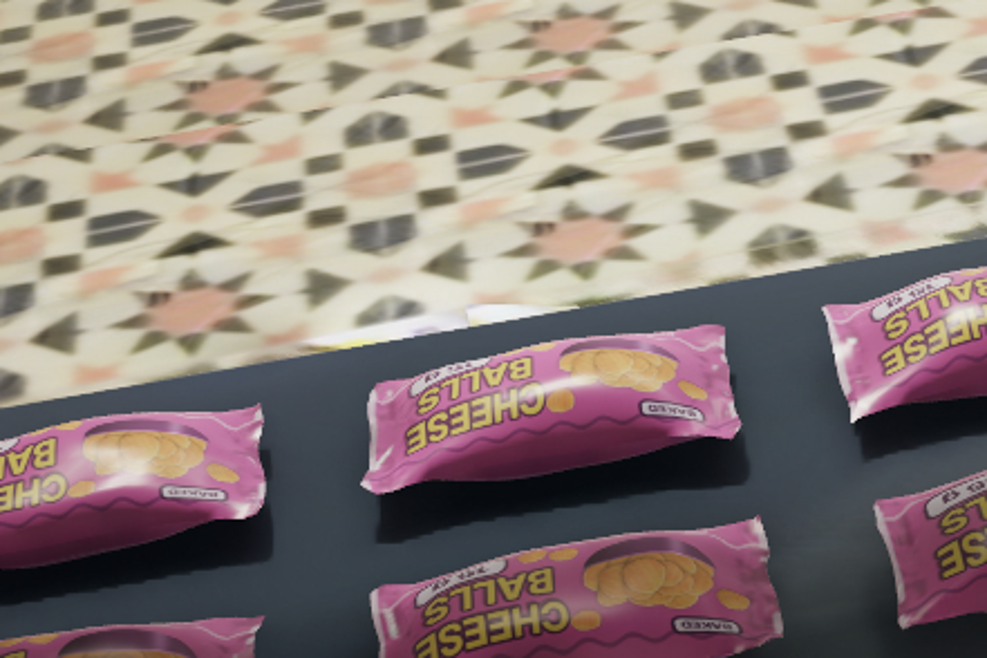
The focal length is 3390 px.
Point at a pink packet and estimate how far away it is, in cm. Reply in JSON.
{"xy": [625, 399], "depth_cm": 119.5}
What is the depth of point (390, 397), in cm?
123.8
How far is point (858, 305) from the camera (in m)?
1.255
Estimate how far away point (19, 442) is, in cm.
121.1
